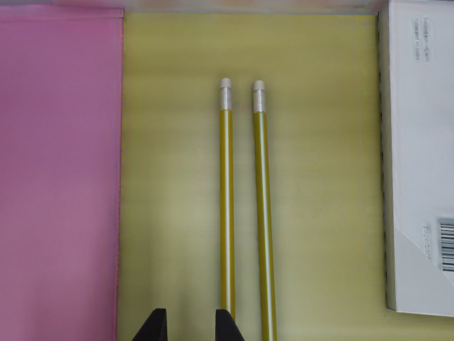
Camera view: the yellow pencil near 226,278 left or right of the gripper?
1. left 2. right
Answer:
2. right
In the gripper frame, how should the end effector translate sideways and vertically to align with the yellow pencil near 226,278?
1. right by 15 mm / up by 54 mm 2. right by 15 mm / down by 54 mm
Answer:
2. right by 15 mm / down by 54 mm
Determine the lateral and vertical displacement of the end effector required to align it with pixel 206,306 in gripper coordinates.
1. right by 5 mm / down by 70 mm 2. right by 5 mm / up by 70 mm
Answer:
1. right by 5 mm / down by 70 mm
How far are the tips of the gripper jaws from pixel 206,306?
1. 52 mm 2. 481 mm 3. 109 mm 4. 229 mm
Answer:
3. 109 mm
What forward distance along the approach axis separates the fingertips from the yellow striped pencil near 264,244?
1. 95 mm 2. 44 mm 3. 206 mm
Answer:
1. 95 mm
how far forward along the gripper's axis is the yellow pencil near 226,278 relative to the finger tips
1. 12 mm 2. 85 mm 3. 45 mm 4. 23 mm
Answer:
2. 85 mm
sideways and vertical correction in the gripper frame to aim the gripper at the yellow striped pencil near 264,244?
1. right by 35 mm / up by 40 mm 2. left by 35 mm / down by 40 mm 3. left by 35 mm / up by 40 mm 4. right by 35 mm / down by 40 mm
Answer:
4. right by 35 mm / down by 40 mm
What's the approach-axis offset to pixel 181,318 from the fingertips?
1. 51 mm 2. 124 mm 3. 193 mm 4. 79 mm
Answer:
4. 79 mm
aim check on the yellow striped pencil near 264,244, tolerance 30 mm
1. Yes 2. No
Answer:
2. No
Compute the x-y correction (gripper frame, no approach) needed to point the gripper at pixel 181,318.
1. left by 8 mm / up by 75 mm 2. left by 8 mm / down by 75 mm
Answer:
2. left by 8 mm / down by 75 mm
